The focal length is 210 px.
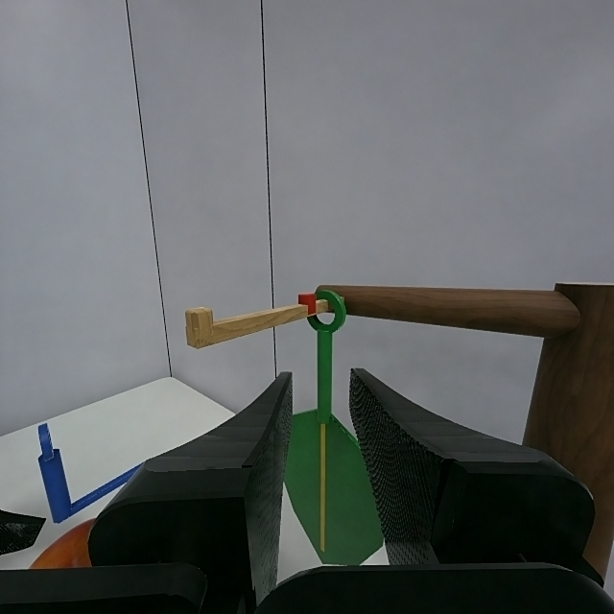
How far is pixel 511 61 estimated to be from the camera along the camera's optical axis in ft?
0.530

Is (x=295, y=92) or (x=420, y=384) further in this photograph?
(x=295, y=92)

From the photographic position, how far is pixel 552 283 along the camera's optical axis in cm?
16.6

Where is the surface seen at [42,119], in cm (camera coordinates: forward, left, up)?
(38.9, 49.1, 34.8)

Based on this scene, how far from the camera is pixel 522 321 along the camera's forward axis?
8.6cm

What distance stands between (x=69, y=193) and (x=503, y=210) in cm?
70.5

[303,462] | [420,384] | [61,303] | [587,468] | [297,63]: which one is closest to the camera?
[587,468]

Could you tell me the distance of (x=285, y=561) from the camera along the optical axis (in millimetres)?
209

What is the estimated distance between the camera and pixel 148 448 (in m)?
0.347

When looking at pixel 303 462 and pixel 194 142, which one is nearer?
pixel 303 462

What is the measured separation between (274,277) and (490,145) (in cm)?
26.9

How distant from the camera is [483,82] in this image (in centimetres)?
17.2

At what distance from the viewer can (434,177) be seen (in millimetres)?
198

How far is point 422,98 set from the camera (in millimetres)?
195

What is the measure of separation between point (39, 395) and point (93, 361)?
0.092 m

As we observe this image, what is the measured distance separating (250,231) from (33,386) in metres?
0.522

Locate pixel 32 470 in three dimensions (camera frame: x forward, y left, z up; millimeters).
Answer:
(310, 407, -242)
